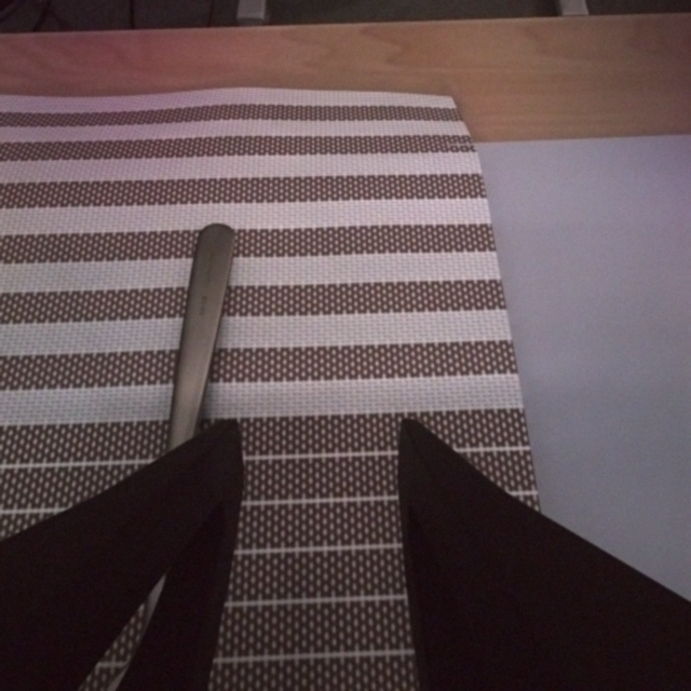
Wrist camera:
Q: Tell me if the silver fork at (193,351) is beyond 20 centimetres from the camera.
A: no
Q: Is the surface at (132,239) nearer than 7 centimetres to the camera or not?
A: no
Q: Measured from the camera, is the surface at (679,193) farther than the surface at (612,445)?
A: yes
Q: From the camera's point of view, is the surface at (231,401) or the surface at (193,123) farther away? Answer in a sentence.
A: Measured from the camera, the farther of the surface at (193,123) and the surface at (231,401) is the surface at (193,123).
Q: Could you estimate how far the surface at (595,365) is from the camera? Answer in a sentence.
A: The surface at (595,365) sits 15.3 centimetres from the camera.
Q: Depth estimate for the surface at (176,315), please. Answer in a sentence.
A: The distance between the camera and the surface at (176,315) comes out to 15.6 centimetres.
